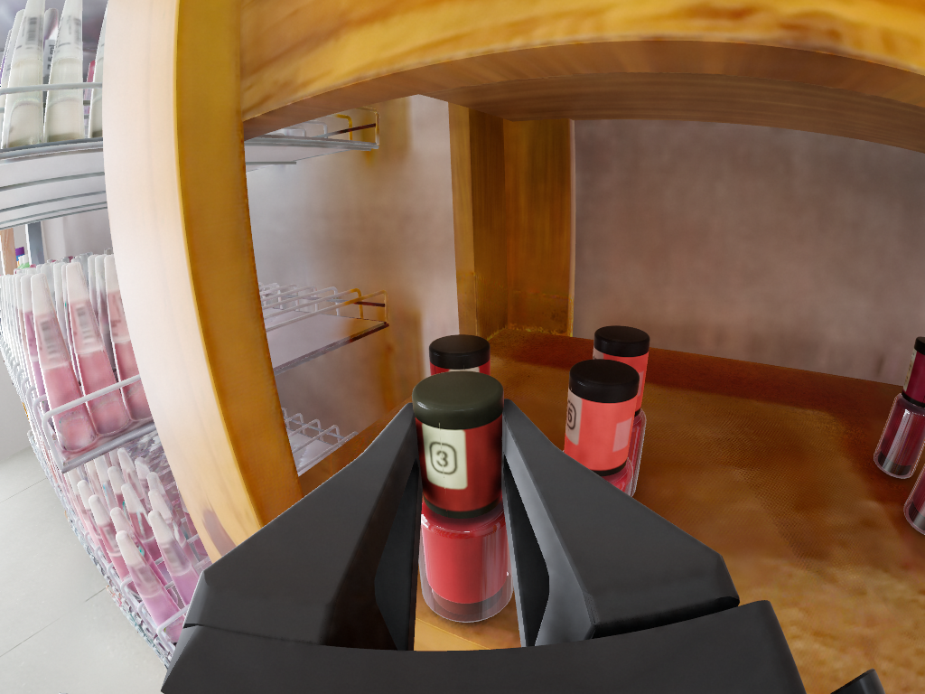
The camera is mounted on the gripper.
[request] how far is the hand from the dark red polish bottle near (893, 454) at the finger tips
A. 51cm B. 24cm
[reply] B.
